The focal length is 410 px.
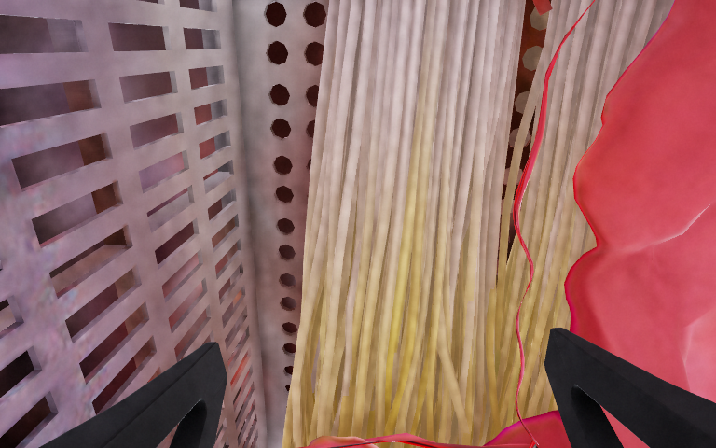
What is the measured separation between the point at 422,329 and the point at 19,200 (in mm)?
168

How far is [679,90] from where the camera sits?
0.118m

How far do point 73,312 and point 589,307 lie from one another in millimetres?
184

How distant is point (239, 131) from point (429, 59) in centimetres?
12.7

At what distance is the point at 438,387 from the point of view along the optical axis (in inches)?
9.07

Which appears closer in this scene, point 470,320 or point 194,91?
point 194,91

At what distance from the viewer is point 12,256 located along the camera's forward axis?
0.106 meters

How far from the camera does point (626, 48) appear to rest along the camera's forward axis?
0.153 m

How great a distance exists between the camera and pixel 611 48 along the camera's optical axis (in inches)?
6.05

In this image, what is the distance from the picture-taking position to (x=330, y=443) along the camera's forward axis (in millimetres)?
213

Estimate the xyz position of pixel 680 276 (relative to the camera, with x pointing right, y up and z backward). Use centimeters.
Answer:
(12.3, -2.0, -15.9)

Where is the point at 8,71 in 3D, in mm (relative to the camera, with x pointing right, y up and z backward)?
(-86, 37, -101)

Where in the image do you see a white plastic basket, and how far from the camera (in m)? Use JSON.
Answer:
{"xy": [263, 309], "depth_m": 0.296}

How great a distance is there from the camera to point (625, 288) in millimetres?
161

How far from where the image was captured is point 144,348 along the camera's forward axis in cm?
17.8

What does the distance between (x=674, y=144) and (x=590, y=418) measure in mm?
81

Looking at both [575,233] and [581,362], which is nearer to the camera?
[581,362]

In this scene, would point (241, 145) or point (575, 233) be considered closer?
point (575, 233)
